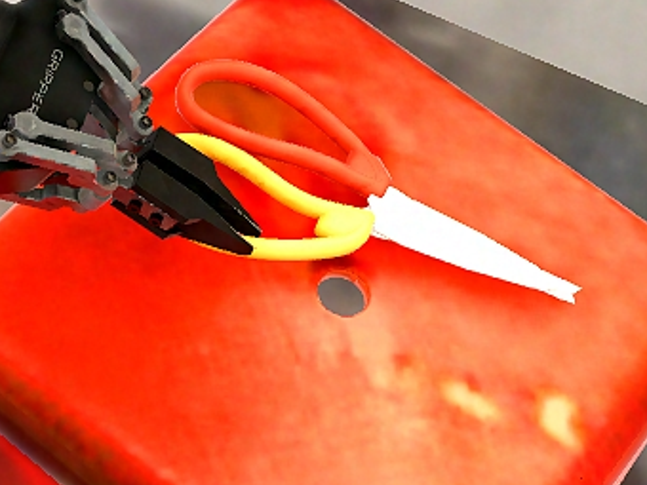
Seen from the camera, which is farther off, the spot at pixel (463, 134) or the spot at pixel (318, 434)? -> The spot at pixel (463, 134).
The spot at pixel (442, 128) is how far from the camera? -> Approximately 71 cm.
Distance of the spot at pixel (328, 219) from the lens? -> Approximately 64 cm.
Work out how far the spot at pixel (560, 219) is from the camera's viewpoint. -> Approximately 70 cm.
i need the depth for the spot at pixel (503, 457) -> Approximately 62 cm.
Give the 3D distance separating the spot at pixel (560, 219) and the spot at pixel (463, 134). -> Approximately 6 cm.
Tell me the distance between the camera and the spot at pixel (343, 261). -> Approximately 66 cm.
